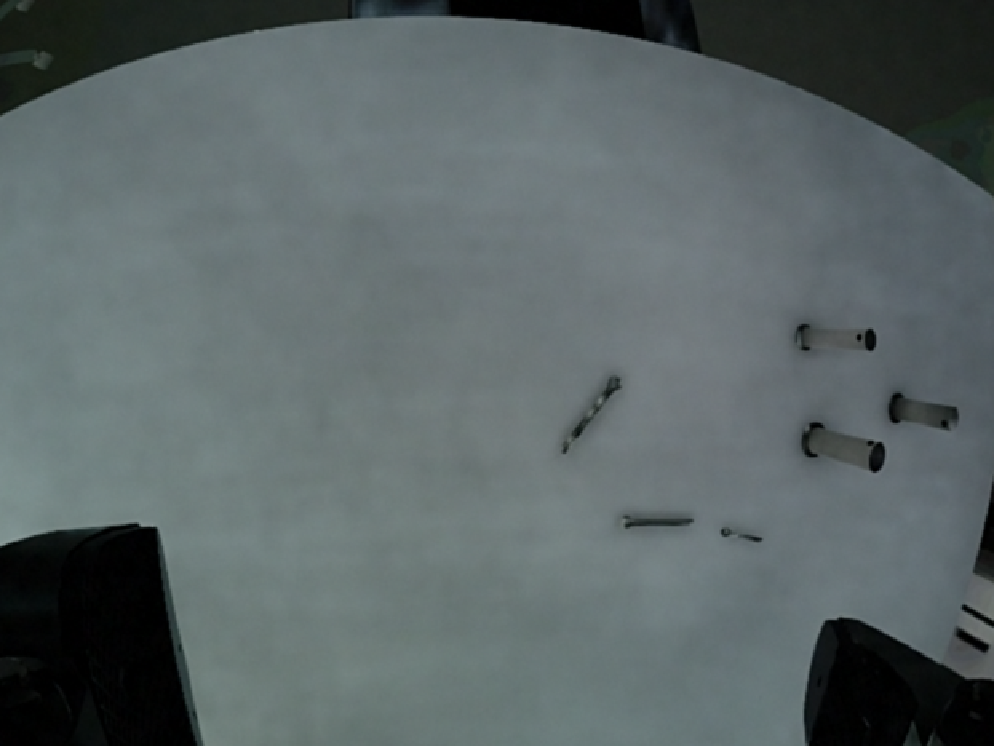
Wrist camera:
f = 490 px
### Please estimate the fingertips' distance from the metal pin seen at (x=828, y=336).
approximately 0.306 metres

### What's the fingertip-to-target distance if the target is point (x=622, y=182)?
approximately 0.270 metres

### What's the depth of point (x=218, y=80) in this frame?
approximately 0.209 metres

### In which lateral direction, left or right, does point (x=218, y=80) sit relative to the gripper?
left

### in my own camera frame should I move up or down so I'm pointing straight at point (x=218, y=80)
up

